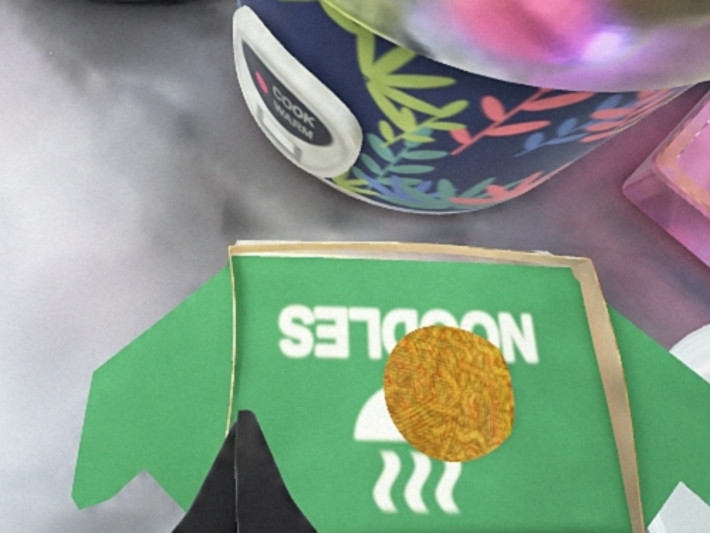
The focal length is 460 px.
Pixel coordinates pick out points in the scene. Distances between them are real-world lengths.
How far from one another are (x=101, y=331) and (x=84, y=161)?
0.415ft

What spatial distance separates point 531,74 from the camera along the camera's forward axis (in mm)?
159

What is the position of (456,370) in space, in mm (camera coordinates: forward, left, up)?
(227, -39, -42)

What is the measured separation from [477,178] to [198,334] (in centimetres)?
17.6

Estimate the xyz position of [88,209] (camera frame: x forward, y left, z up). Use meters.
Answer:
(0.295, 0.194, 0.042)

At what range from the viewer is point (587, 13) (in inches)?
5.28

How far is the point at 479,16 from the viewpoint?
0.454 ft

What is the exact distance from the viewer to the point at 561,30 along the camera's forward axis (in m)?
0.140

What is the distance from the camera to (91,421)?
0.189 m

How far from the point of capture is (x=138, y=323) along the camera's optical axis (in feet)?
0.956

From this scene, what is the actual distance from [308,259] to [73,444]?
0.633 ft

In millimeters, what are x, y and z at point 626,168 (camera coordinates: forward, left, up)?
(396, -199, 83)

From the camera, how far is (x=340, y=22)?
0.586 feet

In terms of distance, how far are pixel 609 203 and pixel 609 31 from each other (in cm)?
27.0

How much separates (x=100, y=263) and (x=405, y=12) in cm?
25.7

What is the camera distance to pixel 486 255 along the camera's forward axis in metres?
0.251

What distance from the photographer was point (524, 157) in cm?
25.2
